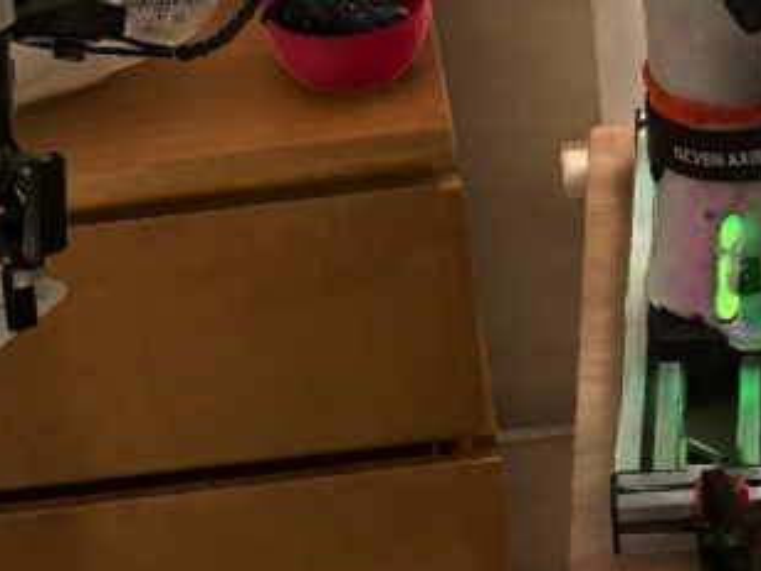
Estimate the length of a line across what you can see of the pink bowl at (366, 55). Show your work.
Real size ≈ 10.0 cm
Opposite edges: (279, 60), (422, 38)
Size in the image = sqrt((422 - 279)^2 + (60 - 38)^2) = 145 px
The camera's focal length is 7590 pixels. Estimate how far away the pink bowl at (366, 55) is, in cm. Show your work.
Distance from the camera = focal length * real size / size in the image = 7590 * 10.0 / 145 = 523.4 cm
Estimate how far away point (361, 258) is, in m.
5.319
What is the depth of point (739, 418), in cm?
480.9
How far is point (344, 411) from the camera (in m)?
5.388
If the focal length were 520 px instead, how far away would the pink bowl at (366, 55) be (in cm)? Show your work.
Distance from the camera = focal length * real size / size in the image = 520 * 10.0 / 145 = 35.9 cm
